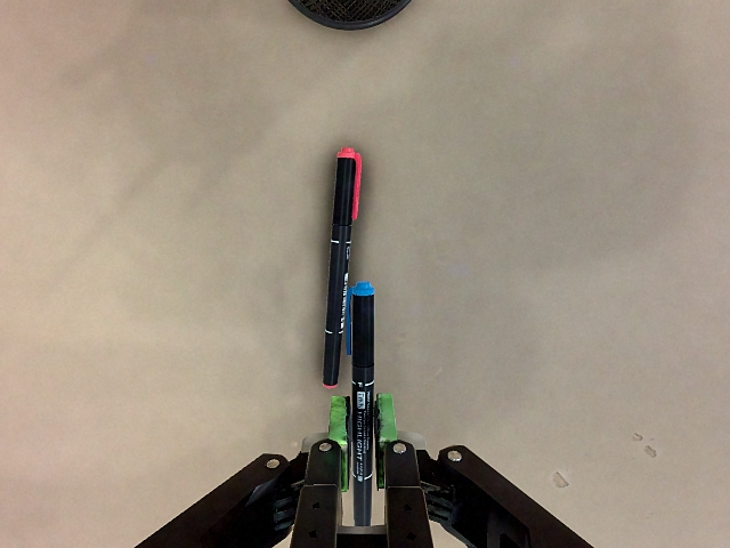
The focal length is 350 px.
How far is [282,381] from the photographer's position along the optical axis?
21.2cm

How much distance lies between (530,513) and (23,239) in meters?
0.272

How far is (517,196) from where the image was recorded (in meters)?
0.191

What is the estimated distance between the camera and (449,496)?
0.391 ft

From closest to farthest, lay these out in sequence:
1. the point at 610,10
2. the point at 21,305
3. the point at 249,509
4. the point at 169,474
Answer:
the point at 249,509 → the point at 610,10 → the point at 21,305 → the point at 169,474

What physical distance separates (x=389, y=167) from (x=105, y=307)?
18.1 cm

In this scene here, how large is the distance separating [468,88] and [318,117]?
78 millimetres

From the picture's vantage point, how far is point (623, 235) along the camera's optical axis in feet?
0.641

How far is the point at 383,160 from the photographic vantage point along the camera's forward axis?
18.8 centimetres

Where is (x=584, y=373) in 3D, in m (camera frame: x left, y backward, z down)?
(-0.132, -0.211, 0.060)

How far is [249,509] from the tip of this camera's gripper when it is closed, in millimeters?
68

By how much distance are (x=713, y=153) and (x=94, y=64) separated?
0.326 m

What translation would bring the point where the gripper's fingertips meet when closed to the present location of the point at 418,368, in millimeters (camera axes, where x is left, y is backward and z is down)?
(-33, -33, -14)

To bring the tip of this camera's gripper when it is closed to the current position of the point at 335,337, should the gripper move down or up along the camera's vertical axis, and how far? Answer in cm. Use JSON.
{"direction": "up", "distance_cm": 3.5}

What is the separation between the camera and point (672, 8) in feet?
0.570

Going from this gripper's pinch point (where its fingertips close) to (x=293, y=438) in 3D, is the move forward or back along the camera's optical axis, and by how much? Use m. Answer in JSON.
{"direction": "forward", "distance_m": 0.042}

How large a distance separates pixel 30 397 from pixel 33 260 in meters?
0.086

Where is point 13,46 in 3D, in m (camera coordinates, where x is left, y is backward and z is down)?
(0.177, -0.177, -0.115)

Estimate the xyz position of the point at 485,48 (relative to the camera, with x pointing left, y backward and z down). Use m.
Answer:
(-0.061, -0.177, -0.114)

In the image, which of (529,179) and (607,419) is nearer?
(529,179)

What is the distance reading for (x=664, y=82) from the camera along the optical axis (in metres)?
0.180

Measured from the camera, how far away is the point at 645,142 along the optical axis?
0.610 feet

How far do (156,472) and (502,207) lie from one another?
0.266 meters

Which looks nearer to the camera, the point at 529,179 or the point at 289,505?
the point at 289,505

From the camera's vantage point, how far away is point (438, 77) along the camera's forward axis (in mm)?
180

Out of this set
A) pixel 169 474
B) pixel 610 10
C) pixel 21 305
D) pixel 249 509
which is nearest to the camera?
pixel 249 509

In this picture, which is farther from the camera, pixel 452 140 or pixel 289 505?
pixel 452 140
